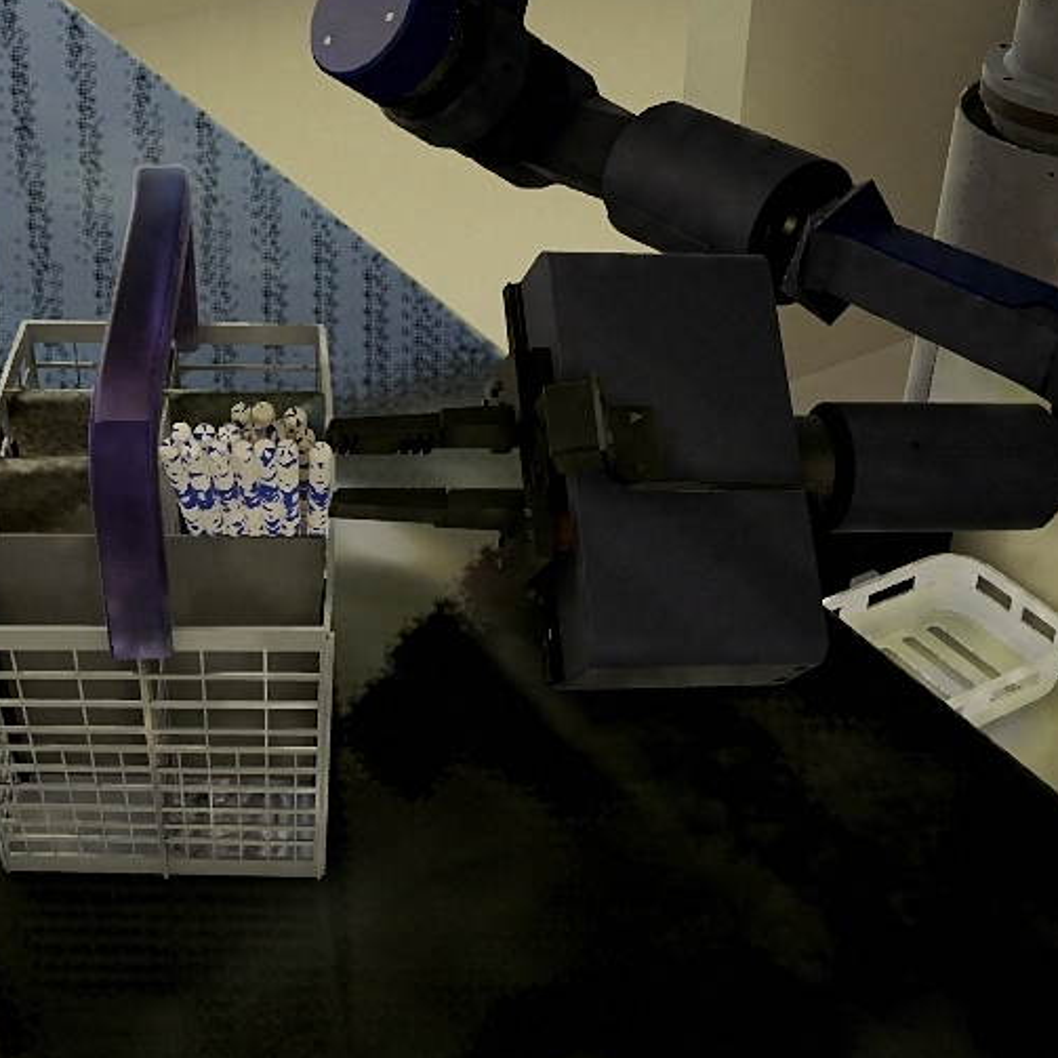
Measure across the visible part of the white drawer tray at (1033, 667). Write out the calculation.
True span ≈ 11.2 cm
Edge pixels: (892, 570), (1046, 693)
Span in pixels = √((1046 - 892)² + (693 - 570)²) = 197 px
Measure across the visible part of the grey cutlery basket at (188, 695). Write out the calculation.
True span ≈ 27.3 cm
Edge pixels: (136, 168), (136, 872)
Span in pixels = 872 - 168 = 704 px
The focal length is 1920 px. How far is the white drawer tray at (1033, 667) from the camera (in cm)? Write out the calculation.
Distance from the camera = focal length · true span / span in pixels = 1920 · 11.2 / 197 = 109.2 cm
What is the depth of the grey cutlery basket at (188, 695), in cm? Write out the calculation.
Distance from the camera = focal length · true span / span in pixels = 1920 · 27.3 / 704 = 74.5 cm
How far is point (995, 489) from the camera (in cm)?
67.6
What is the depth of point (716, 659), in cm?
63.4
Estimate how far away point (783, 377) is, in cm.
66.9
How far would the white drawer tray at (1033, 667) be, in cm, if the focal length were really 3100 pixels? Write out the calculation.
Distance from the camera = focal length · true span / span in pixels = 3100 · 11.2 / 197 = 176.2 cm
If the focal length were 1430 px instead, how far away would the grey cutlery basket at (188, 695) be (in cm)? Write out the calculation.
Distance from the camera = focal length · true span / span in pixels = 1430 · 27.3 / 704 = 55.5 cm
